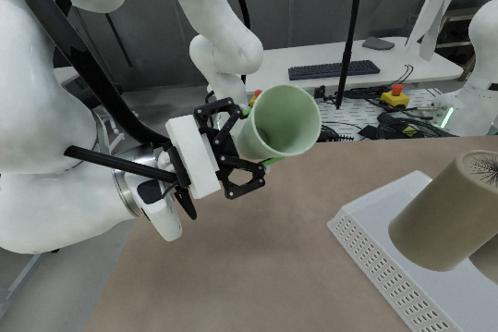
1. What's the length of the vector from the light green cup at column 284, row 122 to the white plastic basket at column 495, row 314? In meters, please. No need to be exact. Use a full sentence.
The distance separating the light green cup at column 284, row 122 and the white plastic basket at column 495, row 314 is roughly 0.35 metres.
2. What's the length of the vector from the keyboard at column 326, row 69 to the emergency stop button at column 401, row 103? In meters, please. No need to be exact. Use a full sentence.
The distance separating the keyboard at column 326, row 69 and the emergency stop button at column 401, row 103 is roughly 0.39 metres.
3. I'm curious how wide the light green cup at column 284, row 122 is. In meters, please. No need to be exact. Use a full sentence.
A grasp on the light green cup at column 284, row 122 requires a jaw opening of about 0.09 metres.
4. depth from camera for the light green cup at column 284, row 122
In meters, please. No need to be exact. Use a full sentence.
The light green cup at column 284, row 122 appears at a camera distance of 0.33 metres.
